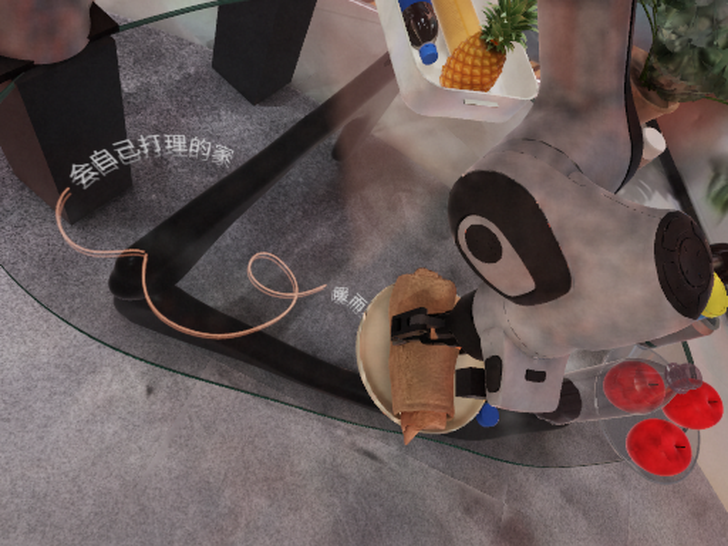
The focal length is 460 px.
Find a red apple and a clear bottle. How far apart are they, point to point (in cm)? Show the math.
Red apple: pixel (668, 452), depth ≈ 61.8 cm
Clear bottle: pixel (624, 393), depth ≈ 51.0 cm
Offset in the image plane ≈ 16.2 cm
Depth offset = 61.8 - 51.0 = 10.8 cm
Straight-line distance = √(offset in the image plane² + depth offset²) = √(16.2² + 10.8²) = 19.5 cm
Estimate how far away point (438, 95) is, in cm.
73.4
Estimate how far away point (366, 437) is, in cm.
93.9
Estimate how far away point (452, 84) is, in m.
0.779
